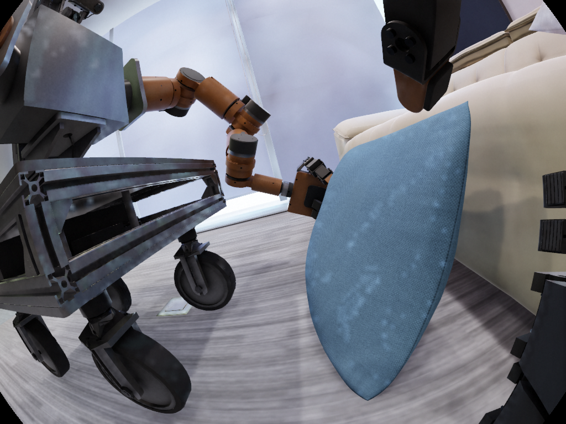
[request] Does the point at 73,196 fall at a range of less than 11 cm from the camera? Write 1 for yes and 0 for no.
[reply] 0
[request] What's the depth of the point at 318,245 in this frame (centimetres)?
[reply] Looks like 41.5 cm.
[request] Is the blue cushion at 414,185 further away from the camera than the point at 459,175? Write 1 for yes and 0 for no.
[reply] 1
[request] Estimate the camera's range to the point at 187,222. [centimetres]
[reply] It's roughly 38.6 cm from the lens.
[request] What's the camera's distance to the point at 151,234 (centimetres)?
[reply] Estimated at 28.8 cm.
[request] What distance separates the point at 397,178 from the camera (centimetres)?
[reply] Somewhere near 28.0 cm.
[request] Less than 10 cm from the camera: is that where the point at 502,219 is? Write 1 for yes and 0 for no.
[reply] 0
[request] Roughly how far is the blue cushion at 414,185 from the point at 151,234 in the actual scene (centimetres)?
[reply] Looks like 35.4 cm.
